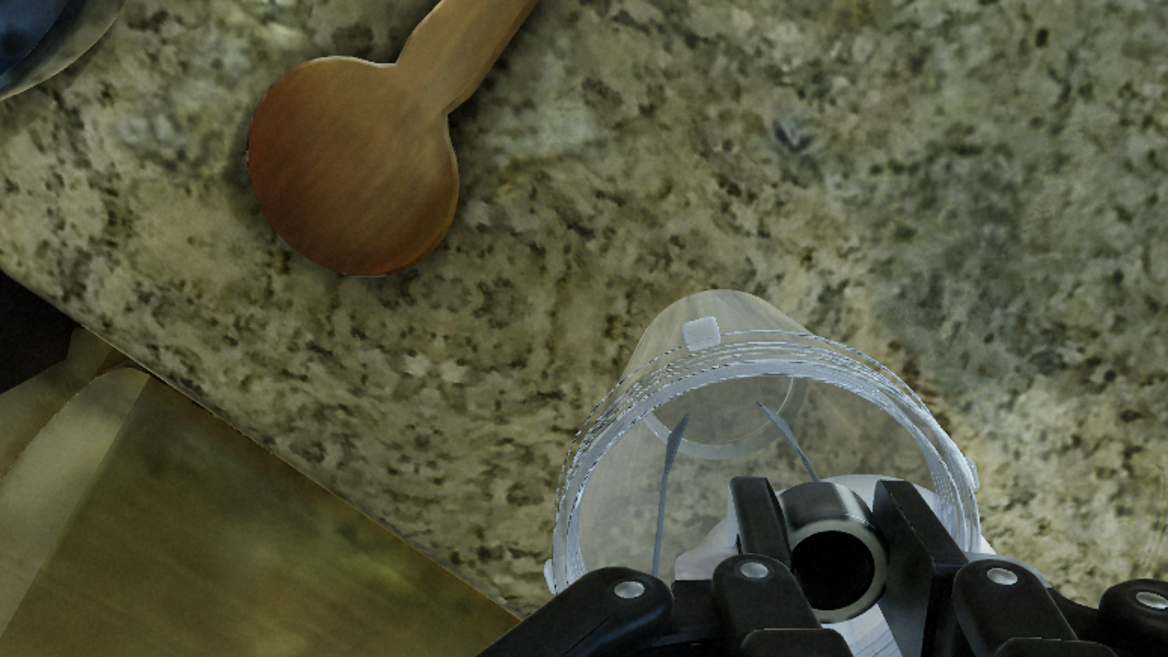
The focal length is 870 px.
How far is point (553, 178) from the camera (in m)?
0.327
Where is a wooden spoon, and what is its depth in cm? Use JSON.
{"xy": [351, 122], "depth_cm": 31.1}
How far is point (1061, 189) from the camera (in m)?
0.322
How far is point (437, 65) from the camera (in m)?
0.298
